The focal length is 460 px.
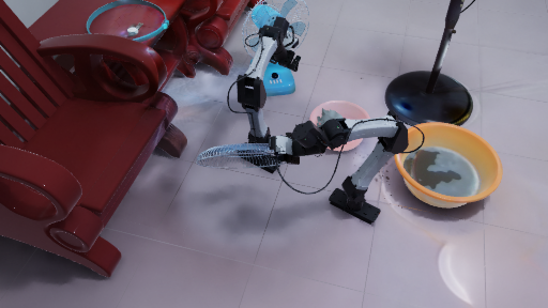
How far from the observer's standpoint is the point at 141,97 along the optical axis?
1794 millimetres

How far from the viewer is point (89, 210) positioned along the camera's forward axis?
1.504 meters

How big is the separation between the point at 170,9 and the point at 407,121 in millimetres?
1184

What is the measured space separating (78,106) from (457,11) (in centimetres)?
158.5

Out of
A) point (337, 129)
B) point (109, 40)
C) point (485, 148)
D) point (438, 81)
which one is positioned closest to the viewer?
point (337, 129)

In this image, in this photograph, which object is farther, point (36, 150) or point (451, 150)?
point (451, 150)

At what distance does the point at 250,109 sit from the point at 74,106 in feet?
2.456

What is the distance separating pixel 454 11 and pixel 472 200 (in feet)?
2.514

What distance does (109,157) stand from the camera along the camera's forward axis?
1.631 meters

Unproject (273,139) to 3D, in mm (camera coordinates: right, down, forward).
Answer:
(-2, -46, 1451)

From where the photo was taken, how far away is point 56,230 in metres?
1.459

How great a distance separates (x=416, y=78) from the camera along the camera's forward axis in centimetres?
227.4

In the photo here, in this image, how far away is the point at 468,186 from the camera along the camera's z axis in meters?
1.851

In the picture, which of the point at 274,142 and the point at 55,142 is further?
the point at 55,142

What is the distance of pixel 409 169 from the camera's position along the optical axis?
191.1 centimetres

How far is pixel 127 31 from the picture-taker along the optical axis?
1.895 metres

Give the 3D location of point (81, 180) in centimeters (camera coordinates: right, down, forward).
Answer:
(-65.3, 8.9, 156.2)
